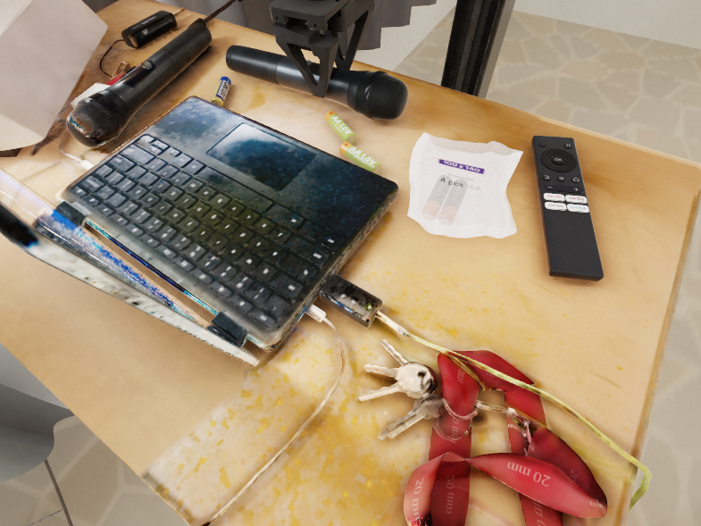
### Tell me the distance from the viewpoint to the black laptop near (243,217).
Somewhere near 368 mm.

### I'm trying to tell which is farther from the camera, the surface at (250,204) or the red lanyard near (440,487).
The surface at (250,204) is more distant.

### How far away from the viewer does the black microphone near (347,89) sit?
Its depth is about 443 mm.

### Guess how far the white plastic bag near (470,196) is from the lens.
Looks like 374 mm.

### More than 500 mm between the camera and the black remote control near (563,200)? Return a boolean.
false

